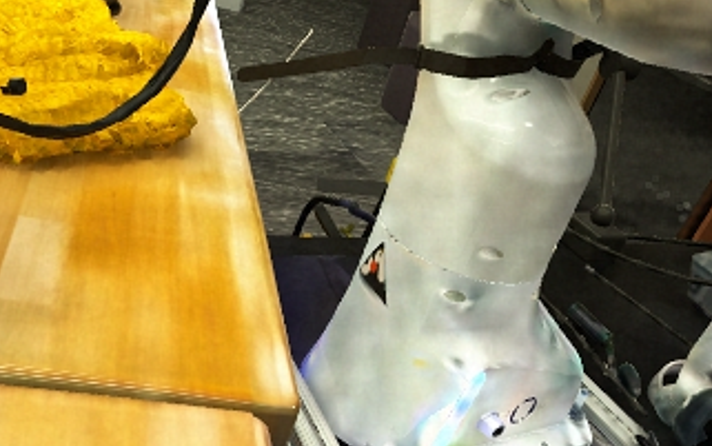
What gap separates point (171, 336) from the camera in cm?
31.4

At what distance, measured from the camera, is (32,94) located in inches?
17.01

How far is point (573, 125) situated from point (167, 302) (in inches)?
10.10

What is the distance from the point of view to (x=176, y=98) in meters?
0.480

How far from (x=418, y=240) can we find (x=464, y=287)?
39mm

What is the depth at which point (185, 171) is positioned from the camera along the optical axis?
45.2cm

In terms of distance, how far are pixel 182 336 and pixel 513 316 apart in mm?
250

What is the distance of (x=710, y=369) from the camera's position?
704mm

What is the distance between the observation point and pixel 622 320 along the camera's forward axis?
2.938 feet

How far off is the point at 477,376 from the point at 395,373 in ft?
0.166

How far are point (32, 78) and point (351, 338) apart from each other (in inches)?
10.19

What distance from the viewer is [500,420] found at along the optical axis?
526 millimetres

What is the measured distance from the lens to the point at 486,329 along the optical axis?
0.497 m

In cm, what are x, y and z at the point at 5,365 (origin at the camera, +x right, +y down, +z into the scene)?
(-12.7, 5.1, 26.8)

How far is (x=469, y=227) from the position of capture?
0.463m

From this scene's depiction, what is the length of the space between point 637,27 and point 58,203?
28.2cm

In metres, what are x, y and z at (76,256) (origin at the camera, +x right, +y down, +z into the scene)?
(-0.126, 0.015, 0.343)

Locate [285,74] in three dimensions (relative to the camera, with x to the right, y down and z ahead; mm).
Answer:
(-44, -89, 482)
